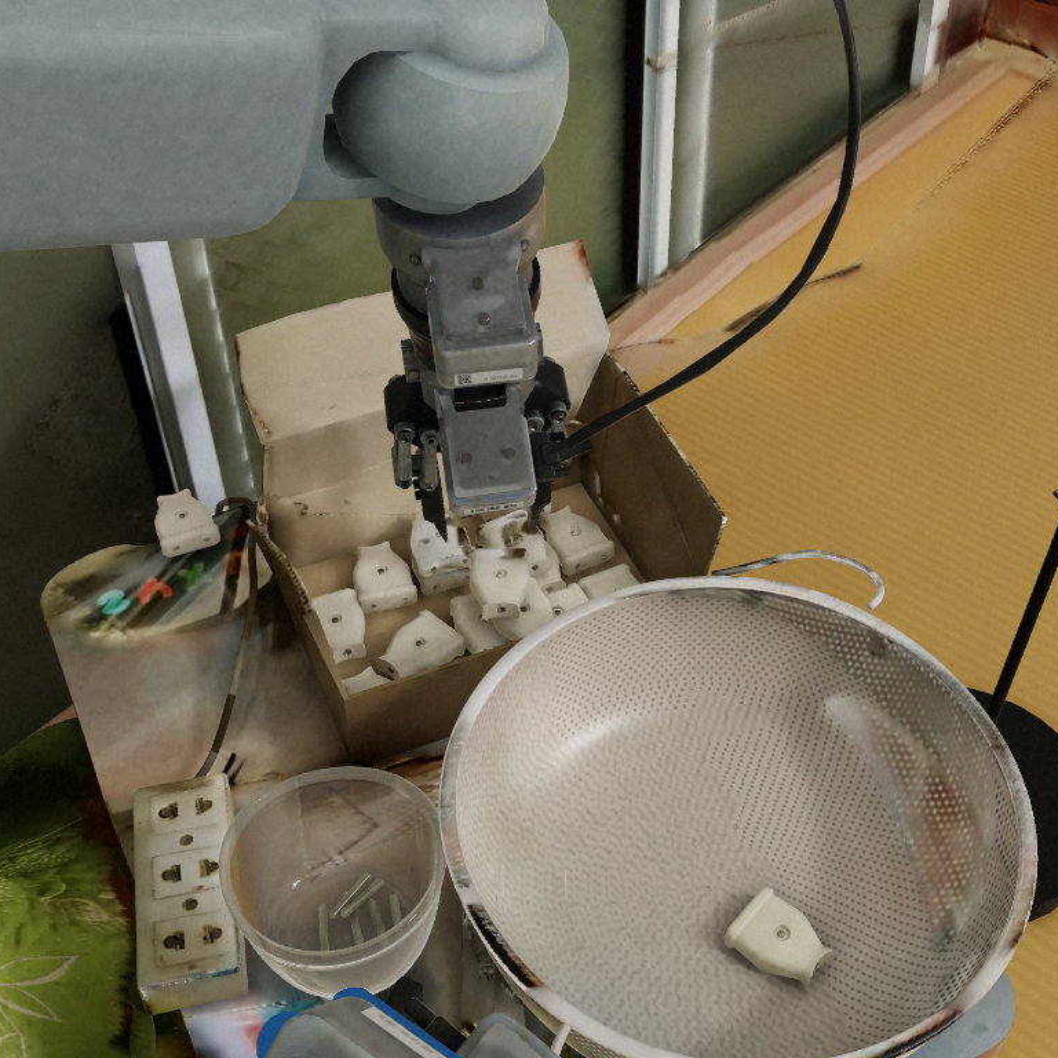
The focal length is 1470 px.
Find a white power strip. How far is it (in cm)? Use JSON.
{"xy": [172, 962], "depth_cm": 70.3}
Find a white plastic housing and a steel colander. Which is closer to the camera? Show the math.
White plastic housing: at (175, 531), depth ≈ 92.8 cm
Steel colander: at (637, 874), depth ≈ 77.0 cm
Depths: 77.0 < 92.8
Closer: steel colander
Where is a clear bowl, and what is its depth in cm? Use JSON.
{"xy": [318, 839], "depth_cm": 76.0}
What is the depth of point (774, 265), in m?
1.731
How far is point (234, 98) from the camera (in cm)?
50.7
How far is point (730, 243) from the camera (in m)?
1.760
